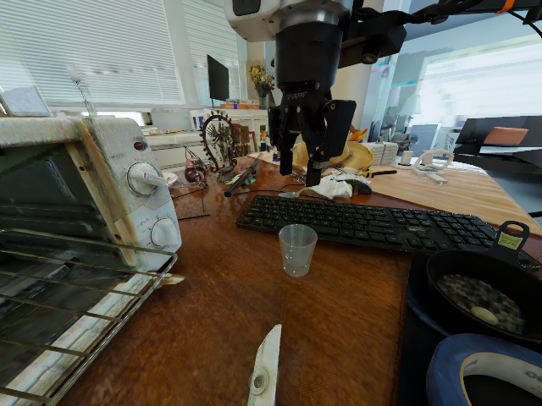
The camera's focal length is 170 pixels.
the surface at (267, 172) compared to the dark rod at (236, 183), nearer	The dark rod at (236, 183)
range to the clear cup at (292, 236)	24.9 centimeters
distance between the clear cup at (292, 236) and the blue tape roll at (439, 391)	17.6 centimeters
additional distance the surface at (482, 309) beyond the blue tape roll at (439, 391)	5.2 centimeters
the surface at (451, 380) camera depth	11.6 centimeters
